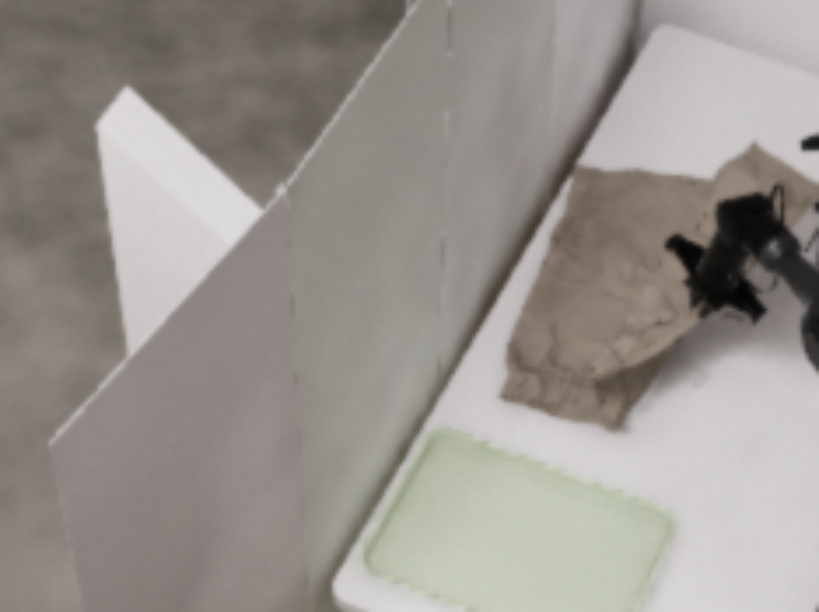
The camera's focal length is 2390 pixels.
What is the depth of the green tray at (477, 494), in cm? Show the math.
Physical span ≈ 36.7 cm
Opposite edges: (392, 493), (647, 590)
Apparent span = sqrt((647 - 392)^2 + (590 - 493)^2) = 273 px
Distance from the camera = focal length * physical span / apparent span = 2390 * 36.7 / 273 = 321.3 cm
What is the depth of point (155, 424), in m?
2.426
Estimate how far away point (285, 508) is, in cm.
286.6
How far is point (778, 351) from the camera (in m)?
3.427
